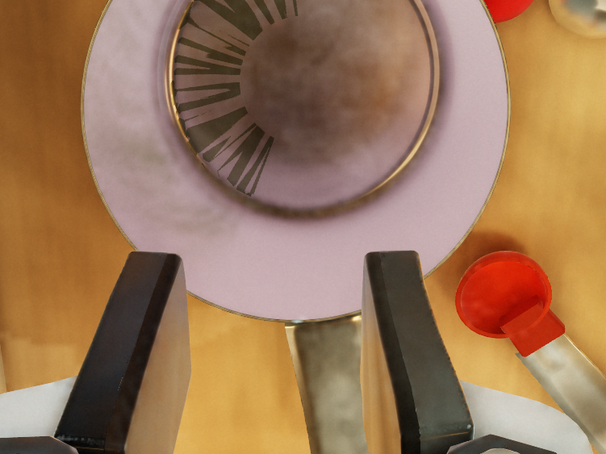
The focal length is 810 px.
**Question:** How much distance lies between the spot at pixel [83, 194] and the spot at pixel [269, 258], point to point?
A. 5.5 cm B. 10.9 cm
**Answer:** A.

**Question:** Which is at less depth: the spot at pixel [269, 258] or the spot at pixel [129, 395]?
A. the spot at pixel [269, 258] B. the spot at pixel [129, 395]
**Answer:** B.

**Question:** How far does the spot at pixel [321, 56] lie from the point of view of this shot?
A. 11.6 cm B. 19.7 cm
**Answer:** B.

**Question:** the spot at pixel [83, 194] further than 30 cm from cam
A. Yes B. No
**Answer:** B.

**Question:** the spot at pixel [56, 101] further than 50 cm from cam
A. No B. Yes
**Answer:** A.

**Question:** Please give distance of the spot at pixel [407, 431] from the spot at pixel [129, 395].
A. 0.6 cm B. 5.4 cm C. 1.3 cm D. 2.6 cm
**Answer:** D.

